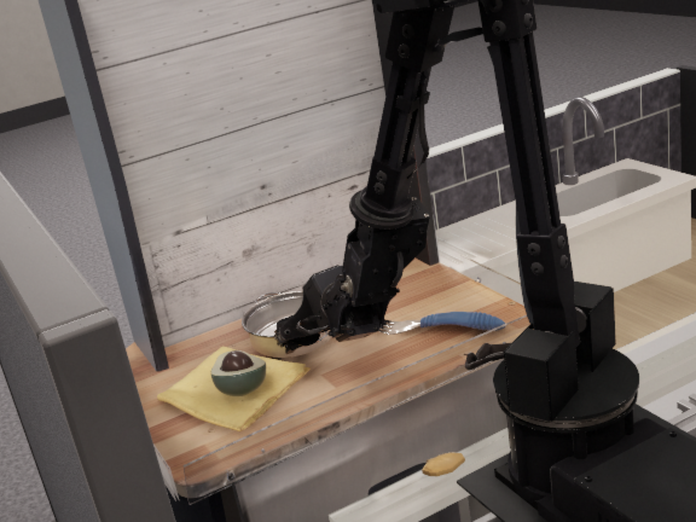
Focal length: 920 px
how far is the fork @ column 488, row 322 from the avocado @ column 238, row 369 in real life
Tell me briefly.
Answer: Approximately 250 millimeters.
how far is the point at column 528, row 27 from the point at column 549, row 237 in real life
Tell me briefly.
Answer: Approximately 134 millimeters.
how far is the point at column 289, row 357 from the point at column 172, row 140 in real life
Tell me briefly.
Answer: Approximately 249 millimeters.
